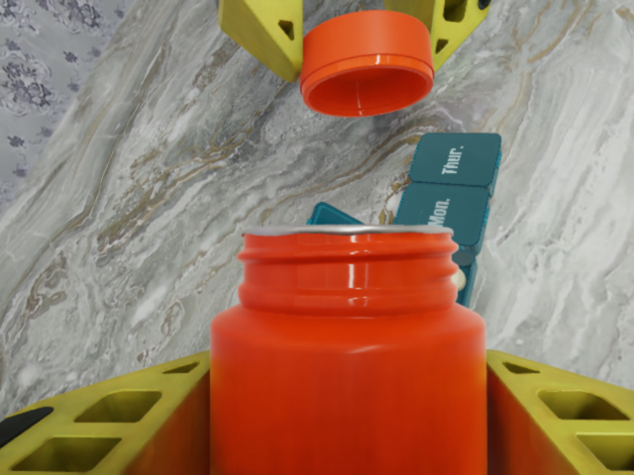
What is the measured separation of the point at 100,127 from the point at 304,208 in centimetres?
27.3

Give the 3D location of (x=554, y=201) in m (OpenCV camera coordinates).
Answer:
(0.110, -0.017, 0.180)

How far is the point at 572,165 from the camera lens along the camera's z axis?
7.18 inches

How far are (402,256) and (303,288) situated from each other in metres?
0.016

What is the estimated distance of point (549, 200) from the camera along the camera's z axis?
0.181 metres

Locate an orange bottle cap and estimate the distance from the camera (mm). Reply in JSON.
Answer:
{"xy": [342, 62], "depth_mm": 132}

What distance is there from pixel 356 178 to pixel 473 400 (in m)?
0.186

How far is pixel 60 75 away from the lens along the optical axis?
0.471 metres

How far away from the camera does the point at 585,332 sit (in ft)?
0.504

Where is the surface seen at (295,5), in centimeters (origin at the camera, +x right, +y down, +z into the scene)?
(-0.7, -7.9, 13.8)

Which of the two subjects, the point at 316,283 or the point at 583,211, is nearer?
the point at 316,283

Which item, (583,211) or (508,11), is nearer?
(583,211)

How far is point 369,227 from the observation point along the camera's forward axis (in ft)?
0.198

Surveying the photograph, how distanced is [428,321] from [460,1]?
0.491 ft

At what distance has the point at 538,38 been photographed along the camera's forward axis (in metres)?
0.220

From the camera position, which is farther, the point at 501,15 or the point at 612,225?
the point at 501,15

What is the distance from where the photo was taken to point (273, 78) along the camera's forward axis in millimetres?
314

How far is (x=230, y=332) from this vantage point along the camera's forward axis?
6.4 centimetres
